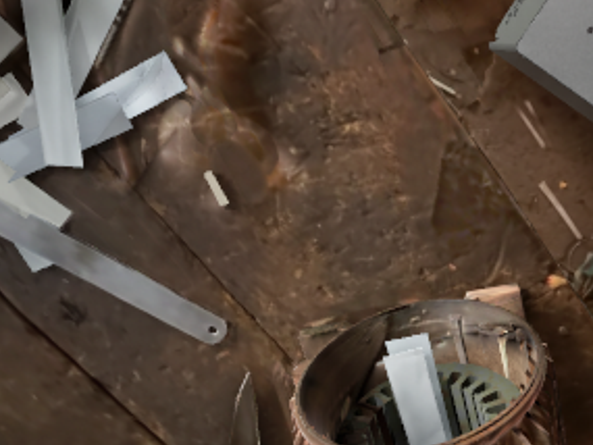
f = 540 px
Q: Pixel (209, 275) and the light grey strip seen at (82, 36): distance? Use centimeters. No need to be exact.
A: 16 cm
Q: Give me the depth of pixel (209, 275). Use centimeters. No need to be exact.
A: 38 cm
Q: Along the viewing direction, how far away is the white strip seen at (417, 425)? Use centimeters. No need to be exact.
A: 33 cm
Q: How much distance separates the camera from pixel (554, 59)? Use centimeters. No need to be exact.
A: 83 cm
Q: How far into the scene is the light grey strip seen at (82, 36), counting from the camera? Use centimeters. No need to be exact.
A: 34 cm
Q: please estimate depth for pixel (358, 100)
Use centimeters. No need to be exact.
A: 33 cm
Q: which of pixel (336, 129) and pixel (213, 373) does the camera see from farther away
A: pixel (213, 373)
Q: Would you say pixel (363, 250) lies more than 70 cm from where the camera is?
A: no
